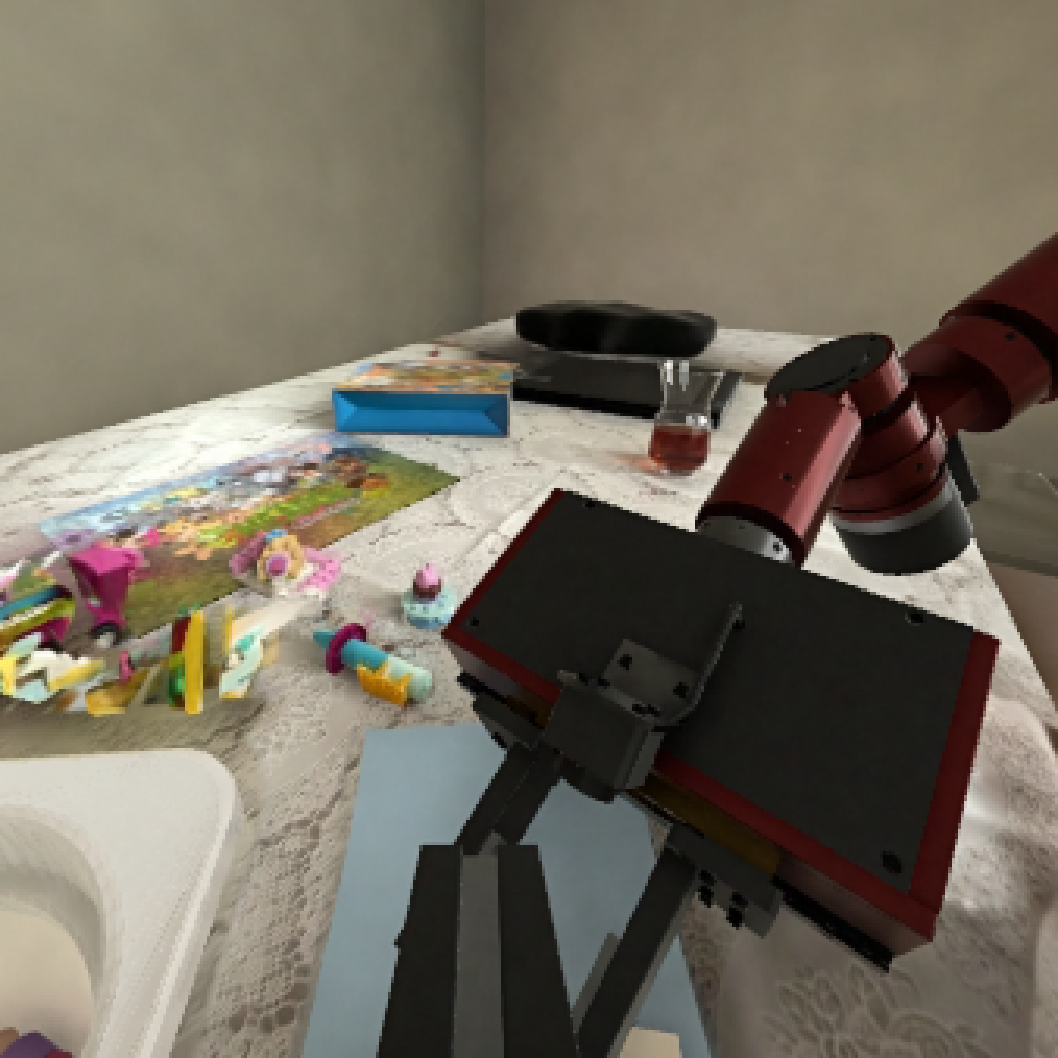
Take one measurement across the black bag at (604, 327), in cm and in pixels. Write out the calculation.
Actual size ≈ 39.6 cm
Opposite edges: (516, 323), (716, 334)
Size in the image = √((716 - 516)² + (334 - 323)²) = 200 px
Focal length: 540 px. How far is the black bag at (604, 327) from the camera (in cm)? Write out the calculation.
Depth = focal length · actual size / size in the image = 540 · 39.6 / 200 = 106.9 cm
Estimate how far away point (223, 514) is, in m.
0.475
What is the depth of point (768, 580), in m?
0.182
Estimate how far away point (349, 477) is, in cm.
54.8
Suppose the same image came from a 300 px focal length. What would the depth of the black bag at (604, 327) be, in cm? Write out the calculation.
Depth = focal length · actual size / size in the image = 300 · 39.6 / 200 = 59.4 cm
